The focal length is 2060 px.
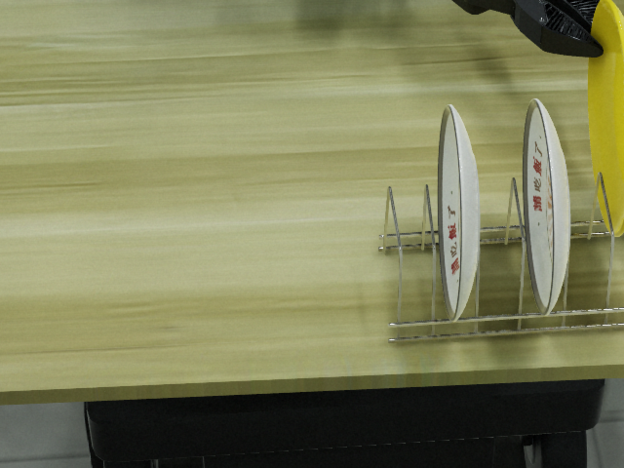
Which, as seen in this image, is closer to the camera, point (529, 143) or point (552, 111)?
point (529, 143)

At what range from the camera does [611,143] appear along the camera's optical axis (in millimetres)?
1793

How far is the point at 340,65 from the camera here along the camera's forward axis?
6.447 ft

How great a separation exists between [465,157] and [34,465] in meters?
1.11

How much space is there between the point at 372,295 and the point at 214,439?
1.906 feet

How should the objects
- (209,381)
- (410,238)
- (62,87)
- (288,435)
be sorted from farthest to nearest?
1. (288,435)
2. (62,87)
3. (410,238)
4. (209,381)

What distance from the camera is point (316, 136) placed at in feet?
6.23

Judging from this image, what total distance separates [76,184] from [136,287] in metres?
0.14

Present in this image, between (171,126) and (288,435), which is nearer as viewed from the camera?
(171,126)

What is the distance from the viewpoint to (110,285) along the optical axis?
177.4 centimetres

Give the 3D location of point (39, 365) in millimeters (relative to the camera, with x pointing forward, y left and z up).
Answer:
(1712, 227, -109)

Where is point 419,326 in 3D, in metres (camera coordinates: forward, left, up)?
(1.736, -0.091, -0.078)

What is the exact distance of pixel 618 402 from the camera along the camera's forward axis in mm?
2598

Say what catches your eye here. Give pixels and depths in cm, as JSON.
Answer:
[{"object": "wire plate rack", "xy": [507, 239], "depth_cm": 179.1}, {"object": "yellow plate", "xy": [608, 136], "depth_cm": 179.9}, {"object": "white patterned plate", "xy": [461, 256], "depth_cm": 161.1}]

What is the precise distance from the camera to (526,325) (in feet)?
5.69

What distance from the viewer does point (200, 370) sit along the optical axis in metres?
1.71

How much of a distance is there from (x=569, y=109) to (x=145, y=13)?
0.43 metres

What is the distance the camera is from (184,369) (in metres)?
1.71
